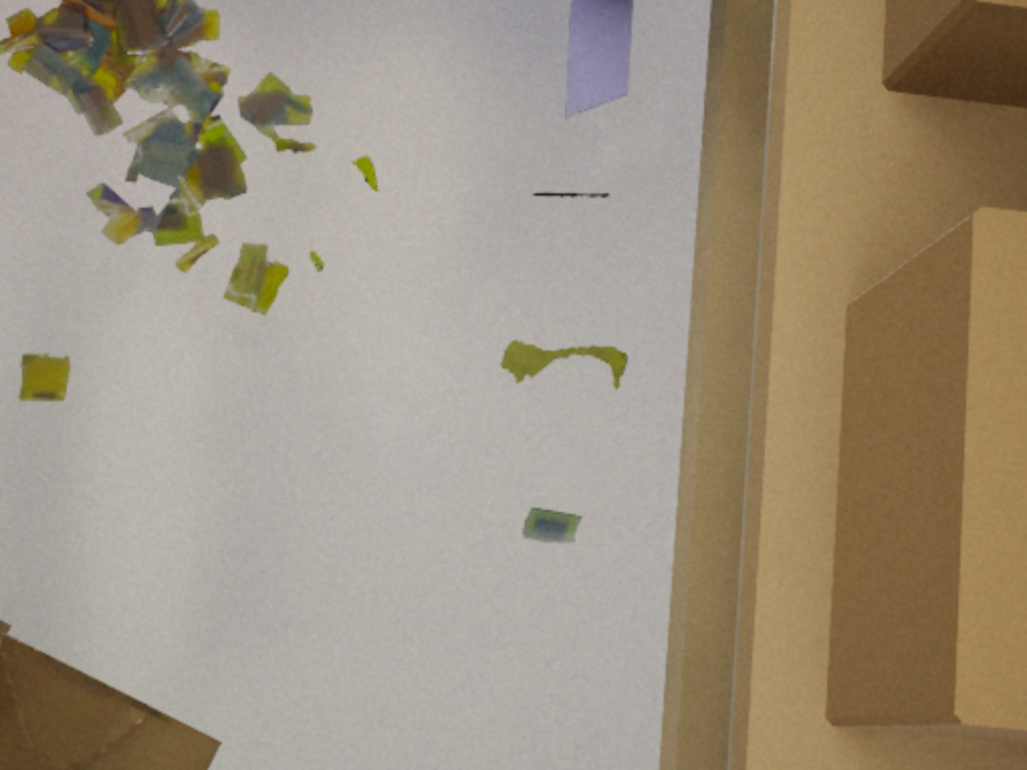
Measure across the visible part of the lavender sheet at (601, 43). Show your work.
Actual size ~ 5.3 cm
Opposite edges: (569, 42), (631, 45)
Apparent size = sqrt((631 - 569)**2 + (45 - 42)**2) = 62 px
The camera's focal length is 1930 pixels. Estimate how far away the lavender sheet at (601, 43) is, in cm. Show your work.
Distance from the camera = focal length * actual size / apparent size = 1930 * 5.3 / 62 = 165.0 cm
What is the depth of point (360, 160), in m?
1.59
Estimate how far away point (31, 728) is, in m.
1.42
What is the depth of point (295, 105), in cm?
159.7
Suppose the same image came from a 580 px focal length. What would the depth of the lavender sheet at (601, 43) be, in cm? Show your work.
Distance from the camera = focal length * actual size / apparent size = 580 * 5.3 / 62 = 49.6 cm
